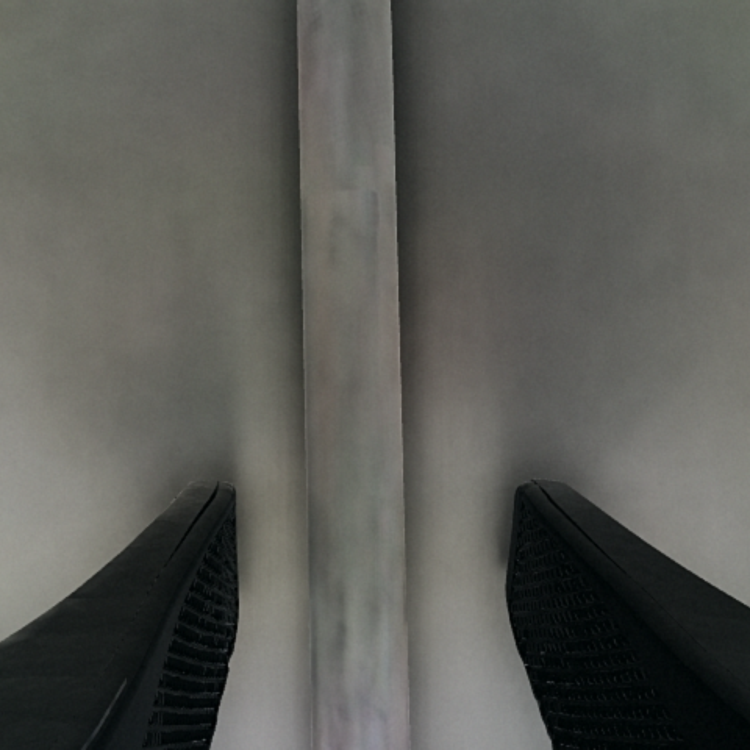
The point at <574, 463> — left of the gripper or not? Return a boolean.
False
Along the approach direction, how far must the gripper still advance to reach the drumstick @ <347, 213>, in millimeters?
13 mm
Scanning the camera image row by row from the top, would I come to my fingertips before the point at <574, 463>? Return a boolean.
False
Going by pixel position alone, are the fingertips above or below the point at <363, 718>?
Above
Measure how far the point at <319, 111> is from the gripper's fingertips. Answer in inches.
2.5 in
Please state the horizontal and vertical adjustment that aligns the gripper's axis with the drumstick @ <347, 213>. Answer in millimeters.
Left: 4 mm, up: 46 mm
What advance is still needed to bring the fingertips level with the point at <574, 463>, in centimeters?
1.4 cm
